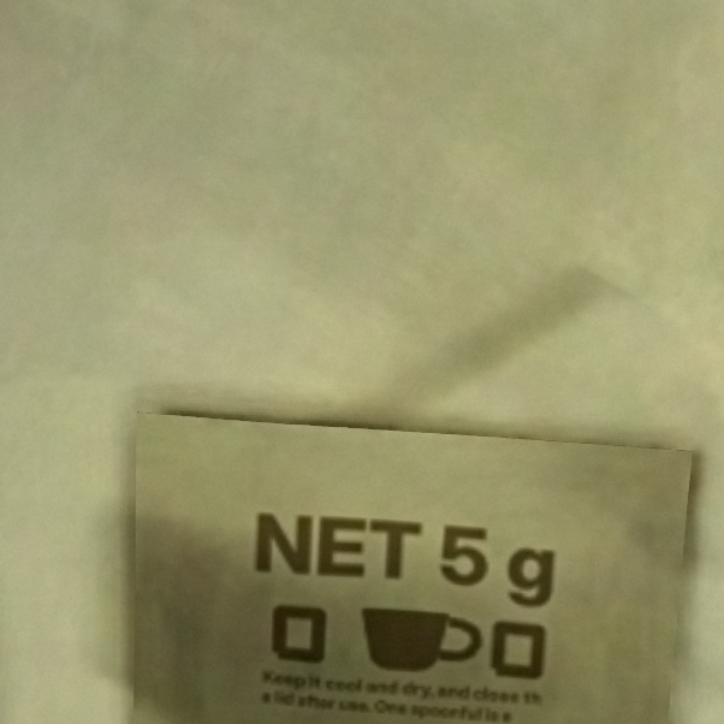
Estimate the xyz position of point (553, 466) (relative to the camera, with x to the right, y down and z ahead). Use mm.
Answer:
(22, 12, 151)

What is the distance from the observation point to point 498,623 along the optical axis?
0.153 metres

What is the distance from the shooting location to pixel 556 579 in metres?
0.151

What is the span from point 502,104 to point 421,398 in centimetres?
3.4

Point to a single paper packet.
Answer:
(312,601)

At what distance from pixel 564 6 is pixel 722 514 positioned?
0.059 metres

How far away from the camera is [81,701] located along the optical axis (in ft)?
0.532

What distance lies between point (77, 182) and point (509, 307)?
0.050 meters

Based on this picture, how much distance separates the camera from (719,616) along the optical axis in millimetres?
154

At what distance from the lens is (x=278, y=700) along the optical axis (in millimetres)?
157

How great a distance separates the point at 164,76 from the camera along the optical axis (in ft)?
0.491

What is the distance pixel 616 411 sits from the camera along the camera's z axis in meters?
0.151

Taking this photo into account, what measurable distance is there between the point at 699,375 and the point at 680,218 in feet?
0.059

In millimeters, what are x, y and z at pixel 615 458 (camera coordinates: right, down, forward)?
(29, 11, 150)

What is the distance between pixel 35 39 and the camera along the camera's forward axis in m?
0.150
